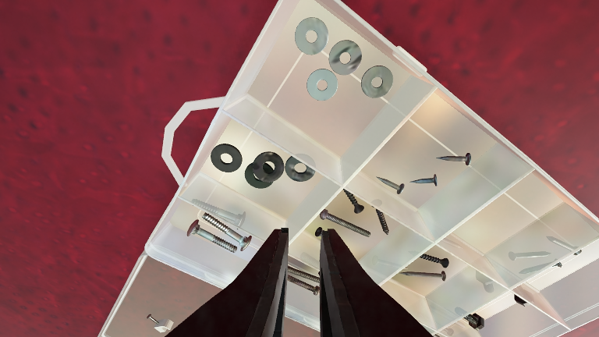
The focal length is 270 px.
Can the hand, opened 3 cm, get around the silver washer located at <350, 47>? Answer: Yes
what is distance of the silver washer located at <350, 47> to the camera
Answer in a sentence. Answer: That's 11.2 cm.
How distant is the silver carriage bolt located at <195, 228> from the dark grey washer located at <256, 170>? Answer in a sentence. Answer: My estimate is 5.4 cm.
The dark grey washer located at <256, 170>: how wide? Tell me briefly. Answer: Approximately 1.7 cm.
